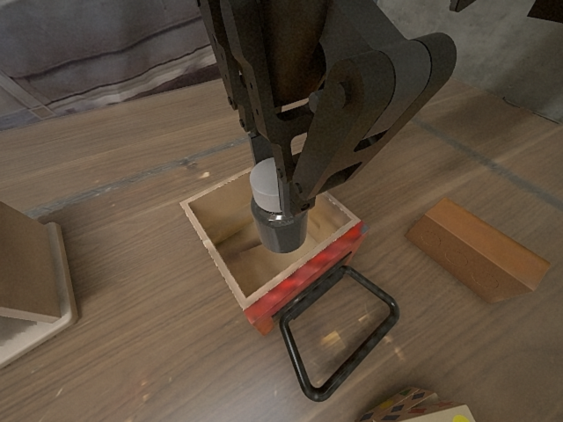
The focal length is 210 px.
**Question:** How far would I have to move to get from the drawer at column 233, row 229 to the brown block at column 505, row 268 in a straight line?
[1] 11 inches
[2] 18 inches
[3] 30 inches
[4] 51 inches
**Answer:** 1

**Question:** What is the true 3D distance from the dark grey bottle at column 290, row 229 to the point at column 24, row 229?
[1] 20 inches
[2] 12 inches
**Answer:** 2

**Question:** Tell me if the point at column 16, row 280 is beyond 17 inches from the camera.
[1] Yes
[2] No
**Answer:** 2

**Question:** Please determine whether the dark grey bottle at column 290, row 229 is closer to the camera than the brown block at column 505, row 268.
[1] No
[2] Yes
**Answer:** 2

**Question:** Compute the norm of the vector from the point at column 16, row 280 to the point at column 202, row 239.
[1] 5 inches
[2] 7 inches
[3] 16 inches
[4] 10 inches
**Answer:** 2

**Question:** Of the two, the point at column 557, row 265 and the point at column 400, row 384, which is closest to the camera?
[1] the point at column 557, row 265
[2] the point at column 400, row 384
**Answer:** 2

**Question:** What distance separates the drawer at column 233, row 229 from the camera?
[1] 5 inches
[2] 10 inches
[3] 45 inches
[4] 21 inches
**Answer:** 2

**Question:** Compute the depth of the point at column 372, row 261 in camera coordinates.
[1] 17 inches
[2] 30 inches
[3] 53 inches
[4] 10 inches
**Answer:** 4

